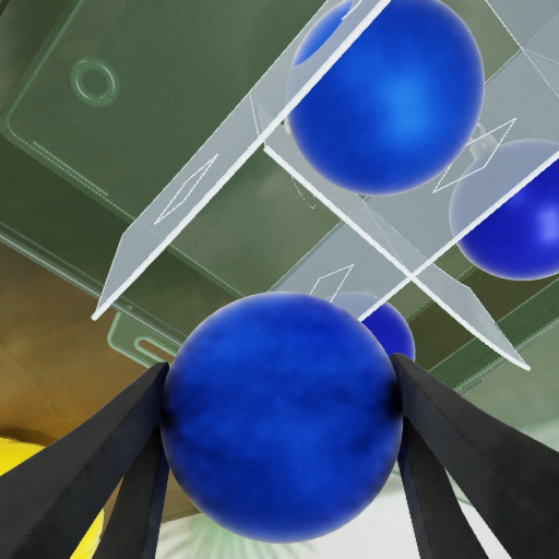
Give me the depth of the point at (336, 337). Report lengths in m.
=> 0.096
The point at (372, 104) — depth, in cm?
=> 11.6
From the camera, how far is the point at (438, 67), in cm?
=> 11.4
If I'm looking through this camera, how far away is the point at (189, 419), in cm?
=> 9.2
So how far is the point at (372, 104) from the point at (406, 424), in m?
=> 0.076
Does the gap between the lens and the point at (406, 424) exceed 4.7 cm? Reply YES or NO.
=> YES
